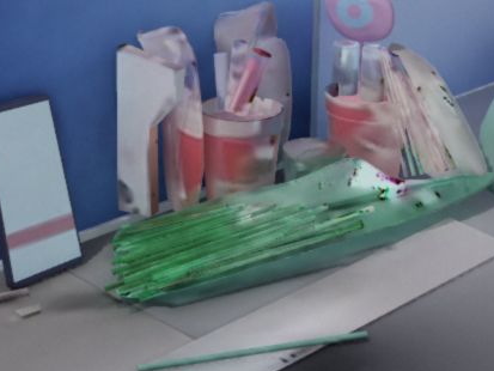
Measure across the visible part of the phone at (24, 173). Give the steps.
Real size ~ 16.0 cm
Endpoints: (9, 101), (46, 276)
Size in the image = sqrt((46 - 9)**2 + (276 - 101)**2) = 179 px
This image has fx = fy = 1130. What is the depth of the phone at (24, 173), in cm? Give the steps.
Depth = focal length * real size / size in the image = 1130 * 16.0 / 179 = 101.0 cm
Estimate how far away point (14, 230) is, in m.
0.987
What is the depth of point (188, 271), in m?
0.959
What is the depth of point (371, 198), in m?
1.109
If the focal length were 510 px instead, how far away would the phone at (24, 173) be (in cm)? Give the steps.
Depth = focal length * real size / size in the image = 510 * 16.0 / 179 = 45.6 cm
